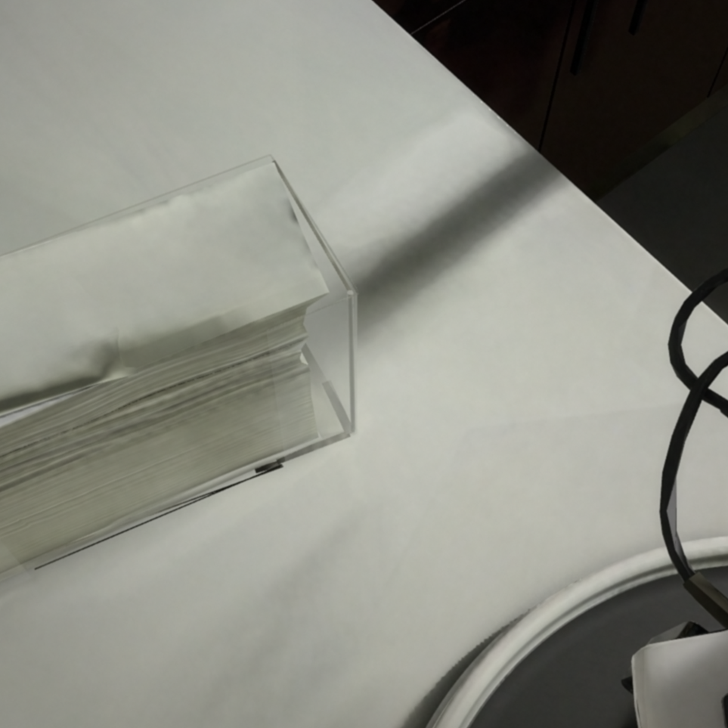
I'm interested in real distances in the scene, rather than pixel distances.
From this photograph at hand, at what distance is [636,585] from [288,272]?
0.903ft

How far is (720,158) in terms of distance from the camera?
190.7 centimetres

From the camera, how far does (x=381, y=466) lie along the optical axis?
73.3cm

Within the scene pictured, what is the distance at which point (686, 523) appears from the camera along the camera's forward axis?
718 mm

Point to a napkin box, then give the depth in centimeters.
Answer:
[320,412], 68.8 centimeters

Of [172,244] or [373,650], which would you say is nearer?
[172,244]

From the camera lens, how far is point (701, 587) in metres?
0.46

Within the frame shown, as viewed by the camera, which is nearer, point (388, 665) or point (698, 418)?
point (388, 665)

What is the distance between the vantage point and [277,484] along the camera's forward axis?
0.73 m

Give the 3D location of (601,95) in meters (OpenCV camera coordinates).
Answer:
(0.327, -0.370, 1.616)

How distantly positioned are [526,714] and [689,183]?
139.8 centimetres

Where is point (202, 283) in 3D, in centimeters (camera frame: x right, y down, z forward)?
(-8.1, -4.0, 58.8)

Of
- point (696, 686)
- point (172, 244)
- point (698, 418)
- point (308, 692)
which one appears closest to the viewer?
point (696, 686)

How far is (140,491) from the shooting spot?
69.1 centimetres

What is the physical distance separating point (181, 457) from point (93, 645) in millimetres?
121

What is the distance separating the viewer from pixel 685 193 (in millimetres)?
1875

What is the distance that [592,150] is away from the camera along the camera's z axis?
1.74 metres

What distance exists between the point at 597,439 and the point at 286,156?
29.9 cm
